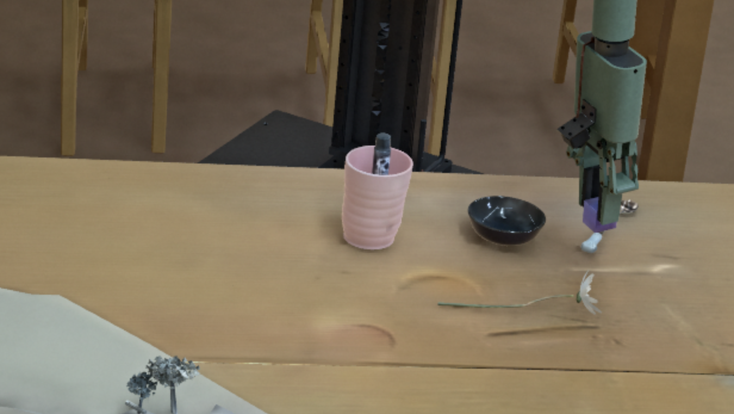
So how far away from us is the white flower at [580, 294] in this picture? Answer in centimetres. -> Depth: 229 cm.
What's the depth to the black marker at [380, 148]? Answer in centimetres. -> About 237 cm.
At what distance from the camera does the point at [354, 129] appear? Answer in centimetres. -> Roughly 335 cm.
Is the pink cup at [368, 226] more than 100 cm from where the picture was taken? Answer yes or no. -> Yes.
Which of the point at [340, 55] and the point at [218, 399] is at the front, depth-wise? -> The closer one is the point at [218, 399].
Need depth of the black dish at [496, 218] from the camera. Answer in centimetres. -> Somewhere near 248 cm.
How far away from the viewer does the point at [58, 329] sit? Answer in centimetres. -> 219 cm, roughly.
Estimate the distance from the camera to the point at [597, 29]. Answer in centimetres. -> Roughly 226 cm.
